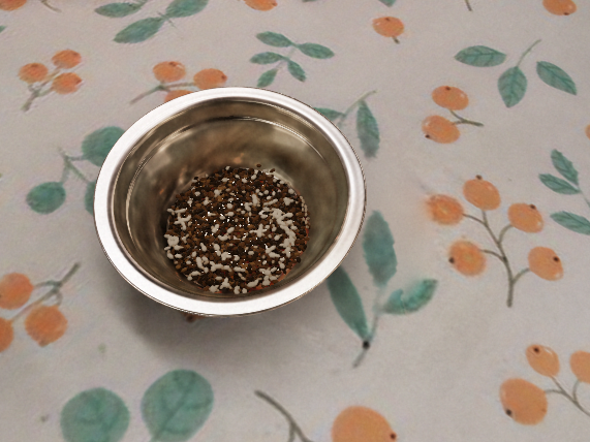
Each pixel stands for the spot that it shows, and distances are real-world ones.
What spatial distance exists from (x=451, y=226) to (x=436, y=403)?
100 mm

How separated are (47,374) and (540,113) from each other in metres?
0.33

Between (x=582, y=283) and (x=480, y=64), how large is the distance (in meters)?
0.17

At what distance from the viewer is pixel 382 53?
1.226ft

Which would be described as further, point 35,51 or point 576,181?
point 35,51

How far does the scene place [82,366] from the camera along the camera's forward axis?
262mm

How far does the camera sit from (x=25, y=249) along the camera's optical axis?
0.29 meters

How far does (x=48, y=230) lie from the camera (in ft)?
0.98

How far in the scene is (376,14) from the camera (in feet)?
1.29

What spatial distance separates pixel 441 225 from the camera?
0.30m

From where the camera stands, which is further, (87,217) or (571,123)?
(571,123)

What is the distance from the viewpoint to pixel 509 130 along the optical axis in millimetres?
340

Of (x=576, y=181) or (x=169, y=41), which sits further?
(x=169, y=41)

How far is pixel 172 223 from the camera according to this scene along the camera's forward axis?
0.975ft

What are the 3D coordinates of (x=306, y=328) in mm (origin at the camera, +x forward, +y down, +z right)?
(273, 56, 6)

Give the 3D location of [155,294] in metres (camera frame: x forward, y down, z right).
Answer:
(0.233, 0.033, -0.062)
